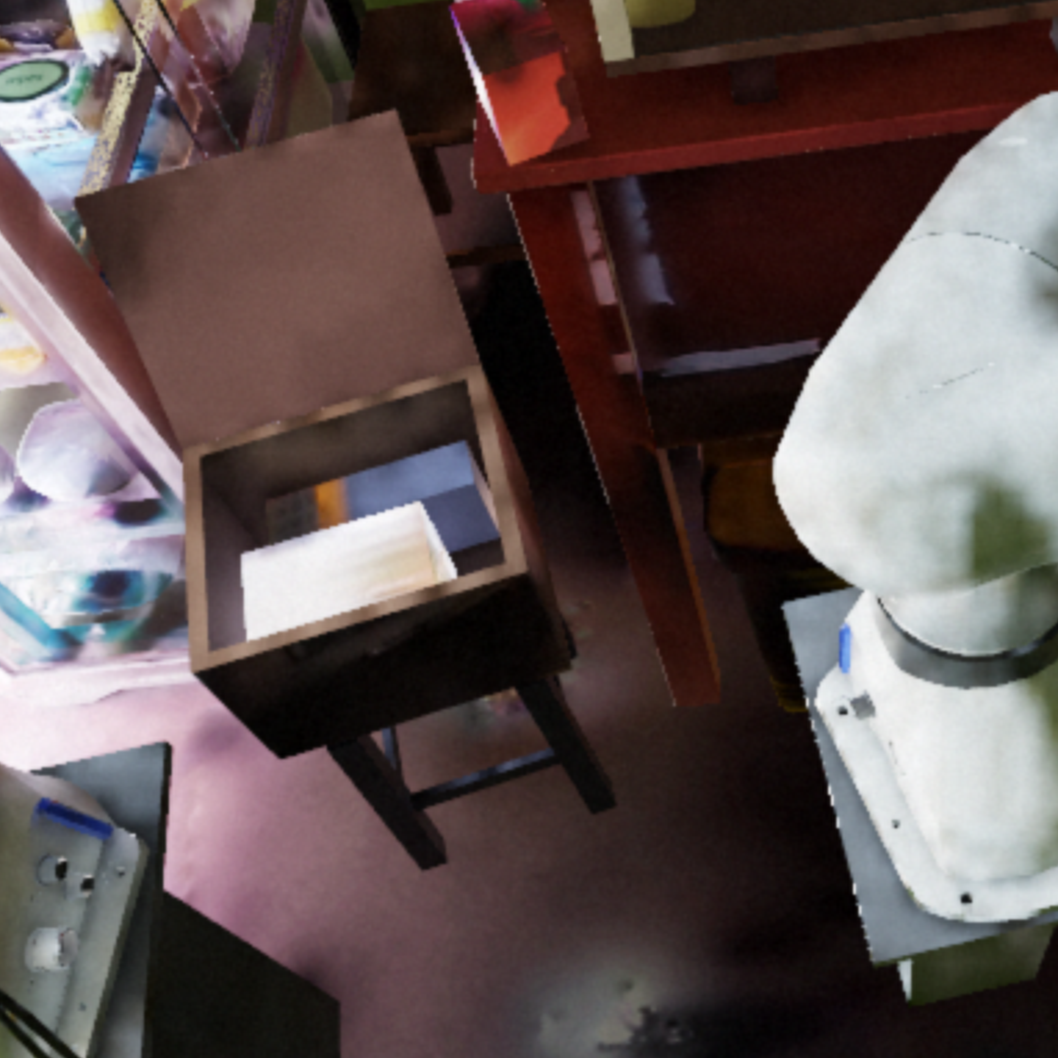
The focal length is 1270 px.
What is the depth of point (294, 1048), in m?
1.048
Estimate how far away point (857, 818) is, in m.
0.761
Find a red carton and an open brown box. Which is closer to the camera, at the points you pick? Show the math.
Red carton: pixel (491, 23), depth ≈ 67.7 cm
Open brown box: pixel (267, 286), depth ≈ 96.0 cm
Compare the depths: 67.7 < 96.0
Closer: red carton
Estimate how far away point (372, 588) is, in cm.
96.2
